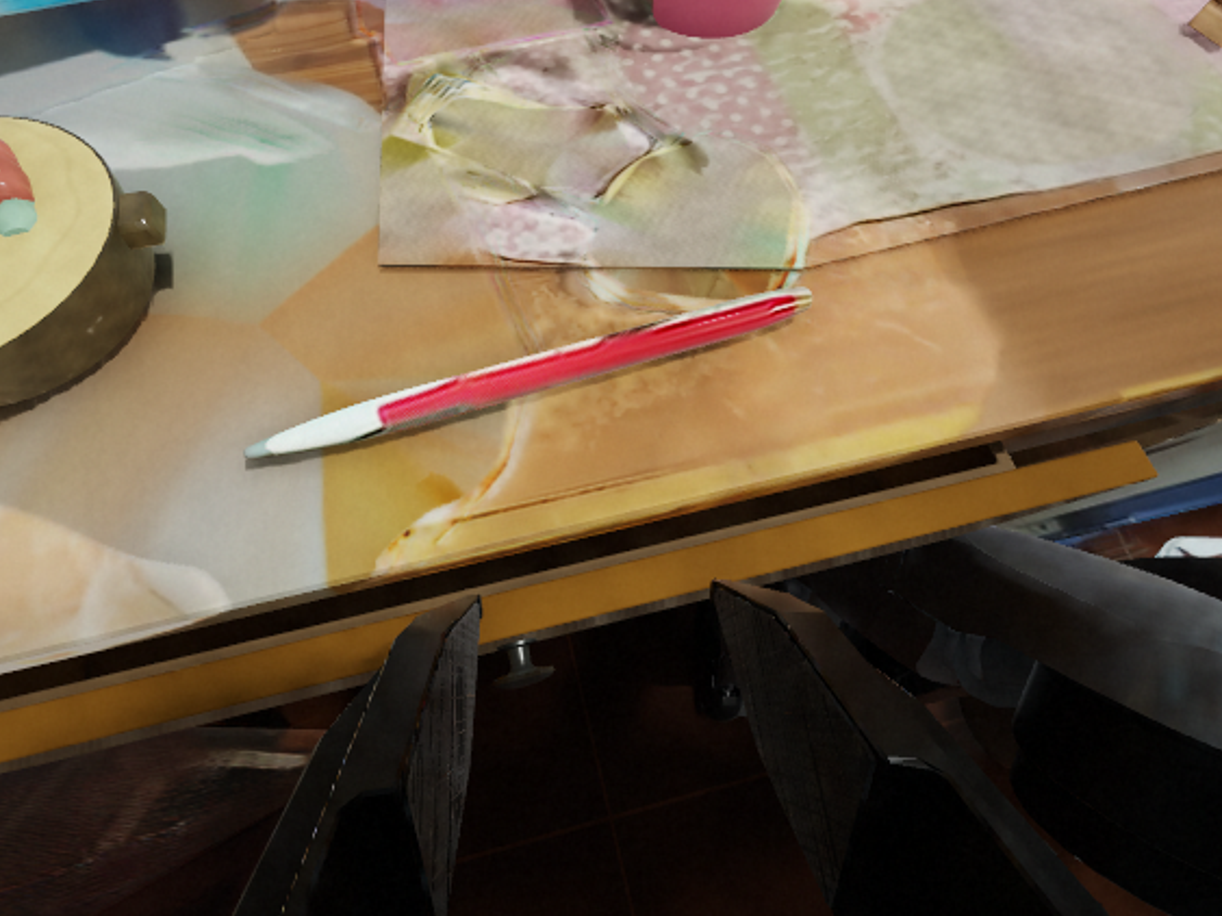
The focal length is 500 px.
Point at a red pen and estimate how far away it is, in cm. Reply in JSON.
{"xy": [517, 374], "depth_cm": 13.5}
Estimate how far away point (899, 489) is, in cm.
17.1
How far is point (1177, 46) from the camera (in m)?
0.190
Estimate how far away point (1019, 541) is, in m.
0.272
